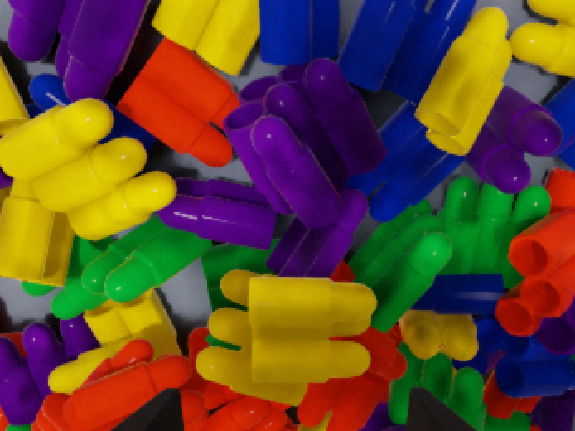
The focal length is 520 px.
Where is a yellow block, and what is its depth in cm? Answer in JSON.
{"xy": [299, 334], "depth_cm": 16.8}
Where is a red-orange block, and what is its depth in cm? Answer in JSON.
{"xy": [194, 96], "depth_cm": 16.1}
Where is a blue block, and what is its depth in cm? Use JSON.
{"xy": [295, 37], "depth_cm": 14.6}
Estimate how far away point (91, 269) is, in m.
0.17
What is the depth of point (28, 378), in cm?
20.6
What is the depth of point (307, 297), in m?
0.15
